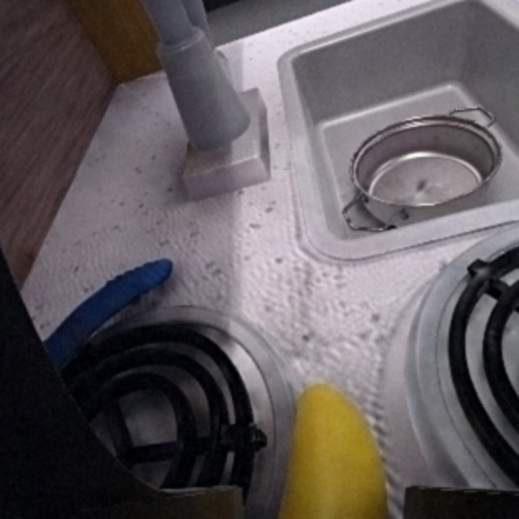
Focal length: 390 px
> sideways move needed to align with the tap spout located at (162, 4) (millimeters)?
My estimate is 73mm left.
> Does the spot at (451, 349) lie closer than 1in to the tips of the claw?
nope
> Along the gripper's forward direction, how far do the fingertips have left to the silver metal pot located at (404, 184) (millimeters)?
218mm in the pointing direction.
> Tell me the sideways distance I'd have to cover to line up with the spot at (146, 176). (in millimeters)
Roughly 114mm left.
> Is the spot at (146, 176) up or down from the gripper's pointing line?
It's up.
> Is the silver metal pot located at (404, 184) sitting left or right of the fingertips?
My answer: right.
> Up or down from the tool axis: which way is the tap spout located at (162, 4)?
It's up in the gripper's frame.
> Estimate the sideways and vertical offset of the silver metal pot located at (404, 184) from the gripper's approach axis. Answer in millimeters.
Go 78mm right and 80mm up.
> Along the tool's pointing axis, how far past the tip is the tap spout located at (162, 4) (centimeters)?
Around 13.5cm forward.
